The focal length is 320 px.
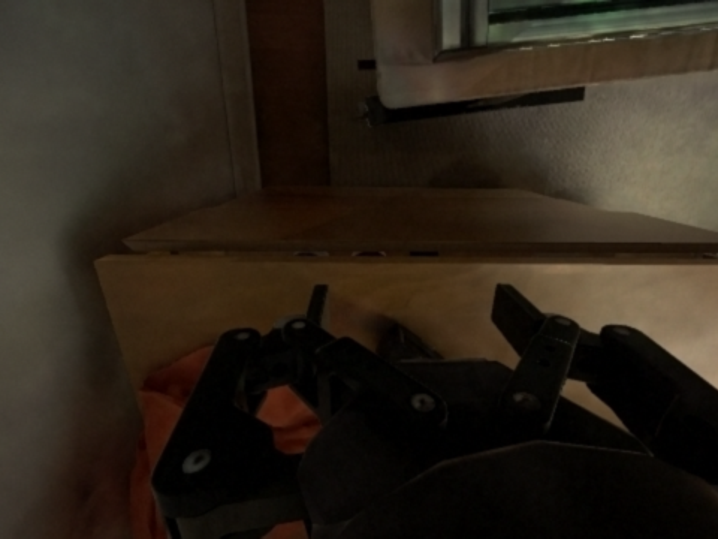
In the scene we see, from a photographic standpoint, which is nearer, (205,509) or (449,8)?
(205,509)

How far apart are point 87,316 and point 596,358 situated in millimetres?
509

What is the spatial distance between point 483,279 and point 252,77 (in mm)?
959

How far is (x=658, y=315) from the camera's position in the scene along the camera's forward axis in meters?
0.37

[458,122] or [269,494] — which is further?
[458,122]

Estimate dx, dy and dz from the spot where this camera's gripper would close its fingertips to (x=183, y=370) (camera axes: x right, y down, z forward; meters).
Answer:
(-0.239, 0.110, 0.219)

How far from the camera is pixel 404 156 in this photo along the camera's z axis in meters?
1.04

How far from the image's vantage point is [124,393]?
47.0cm

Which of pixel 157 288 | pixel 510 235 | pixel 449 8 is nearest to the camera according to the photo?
pixel 449 8

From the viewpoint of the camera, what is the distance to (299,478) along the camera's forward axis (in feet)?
0.23

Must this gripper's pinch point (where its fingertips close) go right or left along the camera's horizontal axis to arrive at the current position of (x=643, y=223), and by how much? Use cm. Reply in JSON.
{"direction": "right", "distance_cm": 42.9}

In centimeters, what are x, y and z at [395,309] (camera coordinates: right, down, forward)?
(4.4, 4.6, 37.0)

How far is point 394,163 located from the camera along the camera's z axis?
104.8cm

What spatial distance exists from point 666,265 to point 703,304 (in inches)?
3.23

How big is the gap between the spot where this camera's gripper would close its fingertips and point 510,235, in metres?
0.30

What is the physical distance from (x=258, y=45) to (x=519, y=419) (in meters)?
1.15

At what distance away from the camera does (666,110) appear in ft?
3.24

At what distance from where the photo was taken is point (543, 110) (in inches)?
38.91

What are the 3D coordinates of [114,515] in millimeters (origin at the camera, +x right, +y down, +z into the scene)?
(-333, 337, 452)

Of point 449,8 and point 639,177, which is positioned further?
point 639,177

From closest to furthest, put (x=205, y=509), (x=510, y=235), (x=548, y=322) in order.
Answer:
(x=205, y=509)
(x=548, y=322)
(x=510, y=235)

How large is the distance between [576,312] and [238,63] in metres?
0.99

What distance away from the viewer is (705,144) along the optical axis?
1025 mm

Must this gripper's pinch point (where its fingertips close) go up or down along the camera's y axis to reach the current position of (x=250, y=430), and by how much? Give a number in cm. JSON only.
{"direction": "down", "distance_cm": 2.6}

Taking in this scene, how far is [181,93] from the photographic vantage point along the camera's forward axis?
614 mm

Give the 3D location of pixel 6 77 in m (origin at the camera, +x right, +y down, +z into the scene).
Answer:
(-0.324, -0.178, 0.310)

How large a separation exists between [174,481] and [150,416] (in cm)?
40.5
